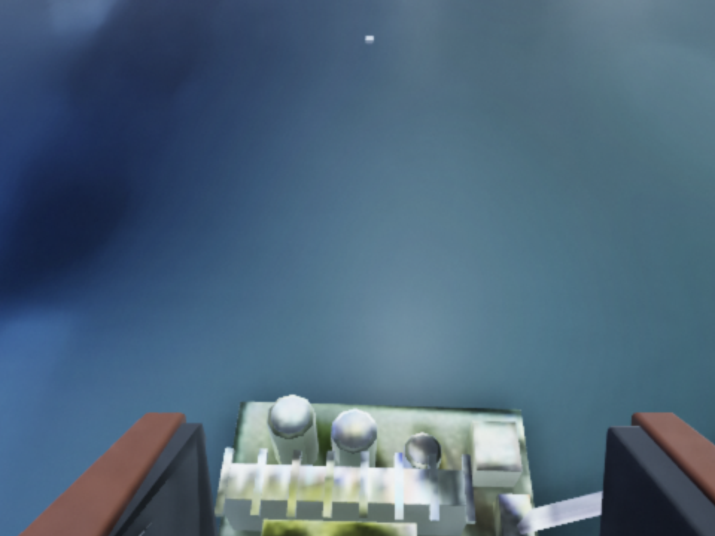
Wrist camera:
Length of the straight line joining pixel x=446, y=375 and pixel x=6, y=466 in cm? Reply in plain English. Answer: Between pixel x=446, y=375 and pixel x=6, y=466, the distance is 11.0 cm.
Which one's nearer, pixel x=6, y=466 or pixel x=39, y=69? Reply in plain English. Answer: Checking pixel x=6, y=466 against pixel x=39, y=69, the one with less depth is pixel x=6, y=466.
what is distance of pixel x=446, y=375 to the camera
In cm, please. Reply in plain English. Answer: Pixel x=446, y=375 sits 16.7 cm from the camera.
